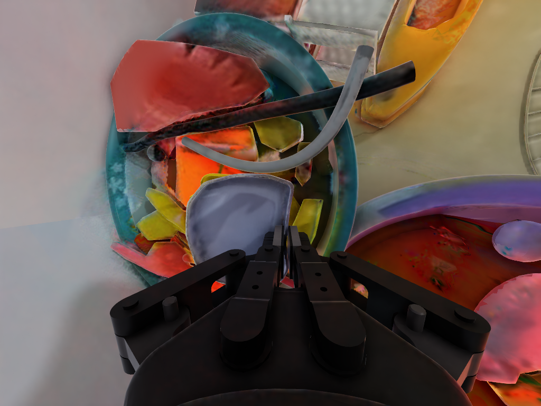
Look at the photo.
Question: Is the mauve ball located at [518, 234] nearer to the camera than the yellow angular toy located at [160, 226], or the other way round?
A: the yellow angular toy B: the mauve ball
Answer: B: the mauve ball

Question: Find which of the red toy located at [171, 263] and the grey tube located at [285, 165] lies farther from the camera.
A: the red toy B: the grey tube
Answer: A: the red toy

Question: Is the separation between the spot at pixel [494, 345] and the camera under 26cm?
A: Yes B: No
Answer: A: Yes

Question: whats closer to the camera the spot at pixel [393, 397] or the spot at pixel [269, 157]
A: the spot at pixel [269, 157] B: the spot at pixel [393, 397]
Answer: B: the spot at pixel [393, 397]

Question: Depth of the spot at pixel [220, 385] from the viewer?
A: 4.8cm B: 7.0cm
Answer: A: 4.8cm

